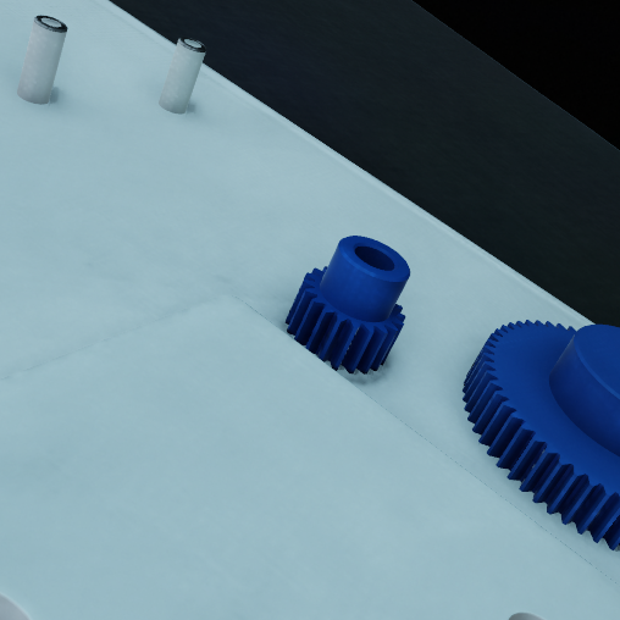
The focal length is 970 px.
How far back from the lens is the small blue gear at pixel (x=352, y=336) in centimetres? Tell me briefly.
The depth is 18.4 centimeters.

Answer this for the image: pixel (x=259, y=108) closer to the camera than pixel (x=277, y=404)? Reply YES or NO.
NO.

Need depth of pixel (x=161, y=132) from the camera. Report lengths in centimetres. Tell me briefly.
Approximately 24.9 centimeters.

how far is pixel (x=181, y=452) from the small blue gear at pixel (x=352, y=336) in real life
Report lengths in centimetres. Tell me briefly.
roughly 6.0 centimeters

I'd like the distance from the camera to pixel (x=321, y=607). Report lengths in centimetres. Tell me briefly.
I'd say 11.9 centimeters.

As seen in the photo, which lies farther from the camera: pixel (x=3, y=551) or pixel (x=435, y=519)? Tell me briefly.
Looks like pixel (x=435, y=519).

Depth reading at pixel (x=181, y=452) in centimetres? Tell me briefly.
I'd estimate 13.2 centimeters.

